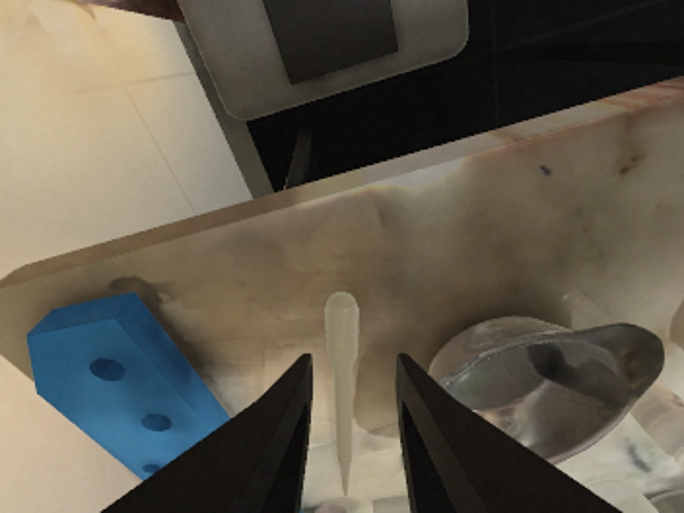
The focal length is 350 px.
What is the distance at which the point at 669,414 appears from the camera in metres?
0.149

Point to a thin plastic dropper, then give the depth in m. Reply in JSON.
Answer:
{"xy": [339, 317], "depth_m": 0.124}

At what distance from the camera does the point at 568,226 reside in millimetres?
124

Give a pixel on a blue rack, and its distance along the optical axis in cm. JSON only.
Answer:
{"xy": [109, 374], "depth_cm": 13.1}

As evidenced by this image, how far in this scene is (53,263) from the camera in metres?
0.132

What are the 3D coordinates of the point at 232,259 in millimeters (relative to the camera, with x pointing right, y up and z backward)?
(-38, -1, -124)

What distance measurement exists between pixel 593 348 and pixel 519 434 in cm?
6.2

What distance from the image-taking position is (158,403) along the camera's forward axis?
5.41 inches

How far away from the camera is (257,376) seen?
0.155 m

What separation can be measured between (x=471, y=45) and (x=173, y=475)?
3.138 feet

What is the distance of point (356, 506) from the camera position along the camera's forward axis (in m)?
0.222

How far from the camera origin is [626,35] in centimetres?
79.3

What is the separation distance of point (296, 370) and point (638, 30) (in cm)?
113.4

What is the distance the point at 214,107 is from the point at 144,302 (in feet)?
2.073

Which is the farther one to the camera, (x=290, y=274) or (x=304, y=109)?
(x=304, y=109)

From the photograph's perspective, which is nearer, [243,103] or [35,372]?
[35,372]

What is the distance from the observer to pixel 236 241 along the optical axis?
0.397 feet

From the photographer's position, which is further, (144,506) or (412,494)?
(412,494)

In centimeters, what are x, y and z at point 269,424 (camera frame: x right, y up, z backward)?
(-1.4, -3.2, -6.5)
